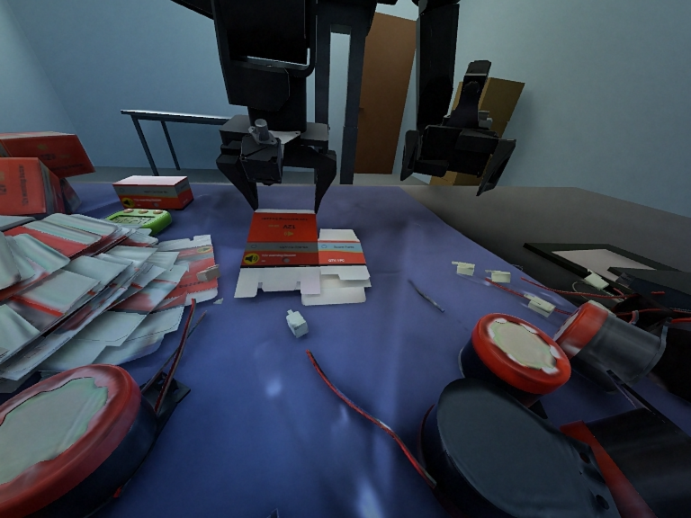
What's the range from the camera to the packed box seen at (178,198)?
It's about 14 in away.
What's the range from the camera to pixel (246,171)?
It's about 6 in away.
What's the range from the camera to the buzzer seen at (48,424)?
It's about 3 in away.
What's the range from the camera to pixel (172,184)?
It's about 13 in away.
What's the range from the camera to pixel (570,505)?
It's about 3 in away.
